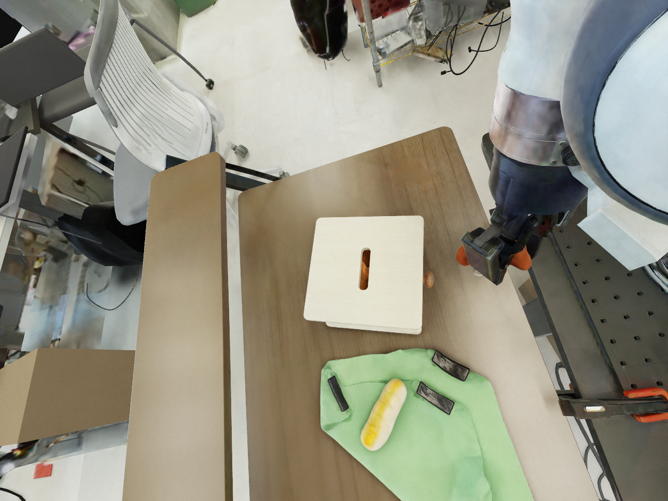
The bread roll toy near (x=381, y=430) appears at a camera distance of 0.40 m.
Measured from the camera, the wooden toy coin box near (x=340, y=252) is 0.41 m away.
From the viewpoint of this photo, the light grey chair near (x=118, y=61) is 0.76 m away.
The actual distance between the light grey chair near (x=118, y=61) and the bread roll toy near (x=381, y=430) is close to 1.01 m.
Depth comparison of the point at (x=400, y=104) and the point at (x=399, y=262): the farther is the point at (x=400, y=104).
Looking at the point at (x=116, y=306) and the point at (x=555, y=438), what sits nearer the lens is the point at (x=555, y=438).
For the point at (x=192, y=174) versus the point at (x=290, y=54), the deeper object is the point at (x=290, y=54).
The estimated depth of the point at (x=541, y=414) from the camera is 0.38 m.
